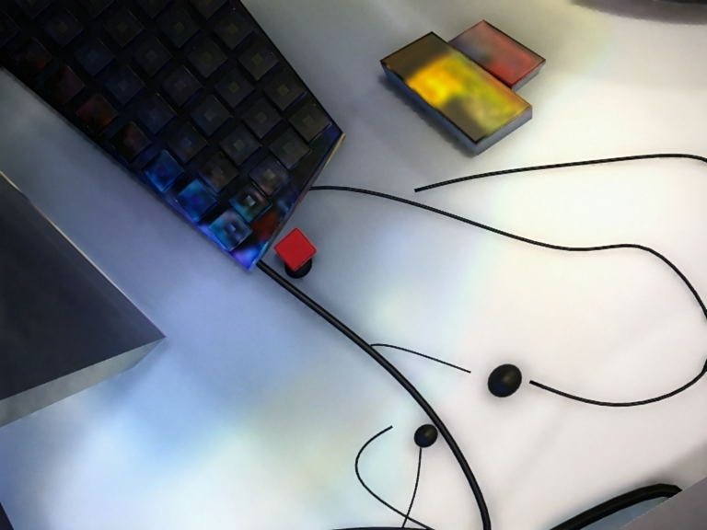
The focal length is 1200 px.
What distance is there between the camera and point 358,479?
0.54 metres

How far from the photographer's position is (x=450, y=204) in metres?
0.55

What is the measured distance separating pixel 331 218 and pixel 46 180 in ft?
0.45

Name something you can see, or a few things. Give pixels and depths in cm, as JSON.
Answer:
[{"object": "small rectangular block", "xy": [489, 118], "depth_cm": 51.7}]

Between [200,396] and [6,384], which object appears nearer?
[6,384]

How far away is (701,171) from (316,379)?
7.75 inches

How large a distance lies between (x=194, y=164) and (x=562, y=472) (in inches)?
8.49

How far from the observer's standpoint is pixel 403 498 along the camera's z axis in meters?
0.54

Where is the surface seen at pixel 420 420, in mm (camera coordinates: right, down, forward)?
(30, 70, 543)

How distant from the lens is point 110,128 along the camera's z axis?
545mm

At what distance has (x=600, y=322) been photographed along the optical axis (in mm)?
537

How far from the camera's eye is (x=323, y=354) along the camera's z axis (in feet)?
1.80

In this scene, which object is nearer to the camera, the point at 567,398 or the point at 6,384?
the point at 6,384

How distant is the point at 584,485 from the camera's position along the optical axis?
1.754 feet

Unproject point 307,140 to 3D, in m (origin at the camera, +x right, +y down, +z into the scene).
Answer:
(-0.020, -0.055, 0.531)

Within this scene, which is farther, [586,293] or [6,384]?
[586,293]

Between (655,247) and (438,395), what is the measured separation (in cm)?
11.8

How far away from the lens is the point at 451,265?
1.785ft
